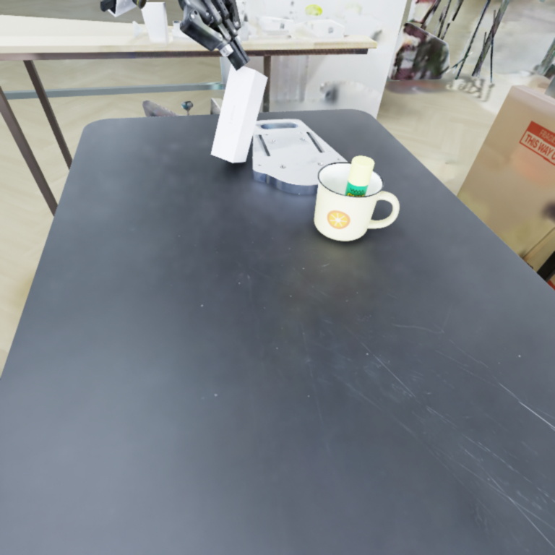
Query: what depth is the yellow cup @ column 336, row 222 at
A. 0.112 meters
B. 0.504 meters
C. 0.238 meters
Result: B.
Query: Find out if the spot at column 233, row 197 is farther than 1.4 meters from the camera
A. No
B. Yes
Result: A.
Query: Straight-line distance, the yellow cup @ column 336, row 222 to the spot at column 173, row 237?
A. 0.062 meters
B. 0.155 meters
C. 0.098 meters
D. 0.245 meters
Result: D.
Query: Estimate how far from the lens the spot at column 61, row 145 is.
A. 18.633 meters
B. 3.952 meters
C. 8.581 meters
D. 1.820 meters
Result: D.
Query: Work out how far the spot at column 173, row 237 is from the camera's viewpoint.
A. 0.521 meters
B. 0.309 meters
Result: A.
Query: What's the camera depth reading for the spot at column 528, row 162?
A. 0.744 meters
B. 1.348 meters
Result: B.
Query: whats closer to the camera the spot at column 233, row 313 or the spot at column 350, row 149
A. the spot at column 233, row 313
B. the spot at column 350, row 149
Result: A.
